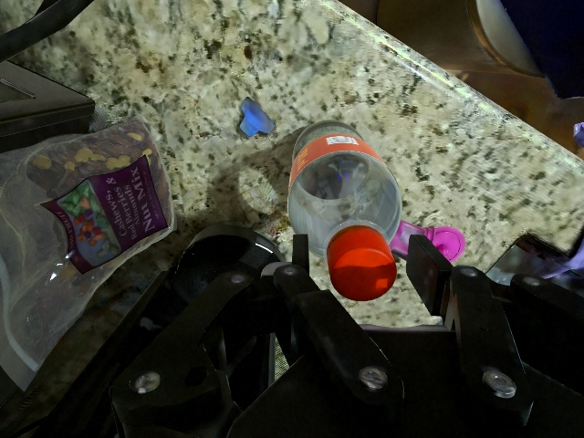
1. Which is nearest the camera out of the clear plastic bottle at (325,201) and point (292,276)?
point (292,276)
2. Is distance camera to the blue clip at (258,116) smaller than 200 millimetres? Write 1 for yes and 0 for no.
0
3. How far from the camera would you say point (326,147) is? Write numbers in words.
two hundred fifteen millimetres
